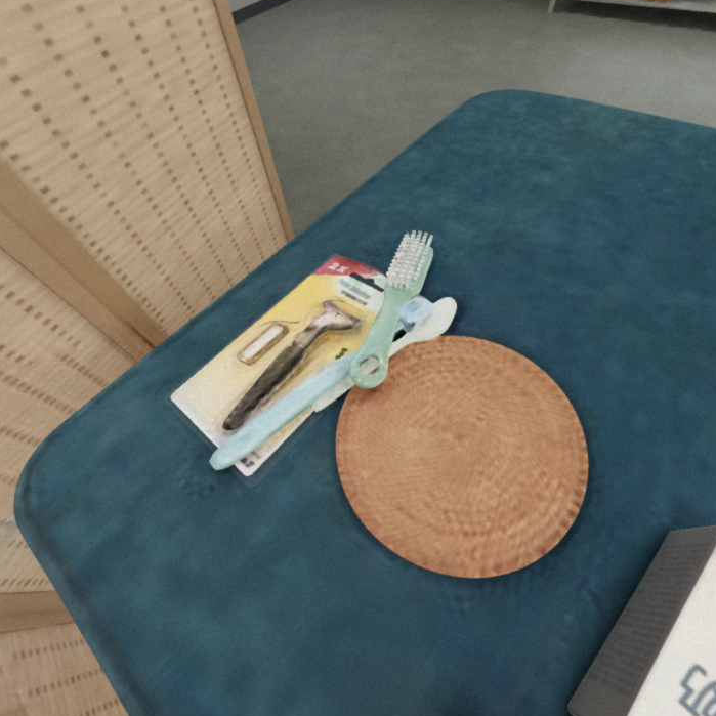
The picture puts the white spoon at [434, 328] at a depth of 26.9 centimeters.
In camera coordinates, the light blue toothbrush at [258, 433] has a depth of 21.8 centimeters.
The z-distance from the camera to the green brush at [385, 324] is 25.4 centimeters.
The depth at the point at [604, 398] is 23.1 centimeters.
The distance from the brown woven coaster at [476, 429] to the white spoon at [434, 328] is 8.6 centimeters.
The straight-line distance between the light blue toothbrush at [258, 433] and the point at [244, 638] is 10.6 centimeters.
